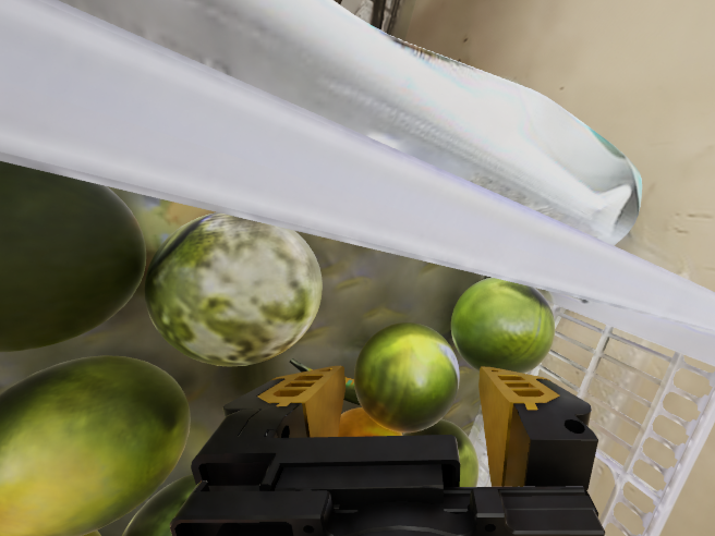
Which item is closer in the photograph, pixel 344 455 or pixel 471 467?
pixel 344 455

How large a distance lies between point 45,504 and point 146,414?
0.03 metres

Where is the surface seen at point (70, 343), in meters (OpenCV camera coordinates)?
(-0.108, 0.031, 0.156)

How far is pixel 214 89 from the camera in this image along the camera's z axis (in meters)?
0.04

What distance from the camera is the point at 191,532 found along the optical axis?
85mm

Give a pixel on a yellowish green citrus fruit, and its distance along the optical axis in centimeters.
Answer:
(57, 427), 11.6 centimeters

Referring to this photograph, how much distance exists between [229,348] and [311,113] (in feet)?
0.32

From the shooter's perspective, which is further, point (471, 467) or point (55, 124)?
point (471, 467)

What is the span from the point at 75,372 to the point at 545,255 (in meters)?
0.15

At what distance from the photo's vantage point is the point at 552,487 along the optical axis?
0.07m

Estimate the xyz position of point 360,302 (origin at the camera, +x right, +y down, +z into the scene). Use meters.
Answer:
(0.007, 0.020, 0.192)

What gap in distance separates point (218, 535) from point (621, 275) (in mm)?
112

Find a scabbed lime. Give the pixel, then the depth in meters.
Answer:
(247, 316), 0.115 meters

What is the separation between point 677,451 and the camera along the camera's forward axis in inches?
5.26

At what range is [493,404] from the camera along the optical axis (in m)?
0.13

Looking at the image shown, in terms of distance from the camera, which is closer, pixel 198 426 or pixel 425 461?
pixel 425 461

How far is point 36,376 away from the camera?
0.428 ft

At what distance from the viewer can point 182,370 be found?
0.17 m

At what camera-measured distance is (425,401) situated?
0.15 m
